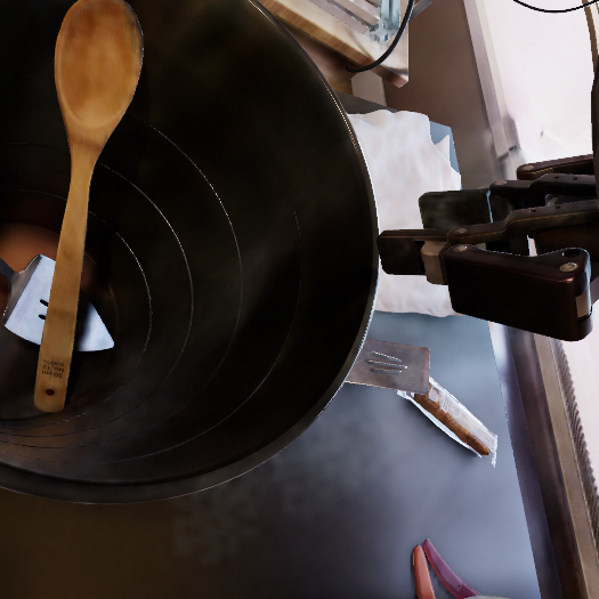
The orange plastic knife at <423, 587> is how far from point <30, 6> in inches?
24.3 inches
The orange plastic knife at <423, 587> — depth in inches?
25.6 inches
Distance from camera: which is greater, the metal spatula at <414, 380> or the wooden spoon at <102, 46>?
The metal spatula
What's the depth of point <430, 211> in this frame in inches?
13.1 inches
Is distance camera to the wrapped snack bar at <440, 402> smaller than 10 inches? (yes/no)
No
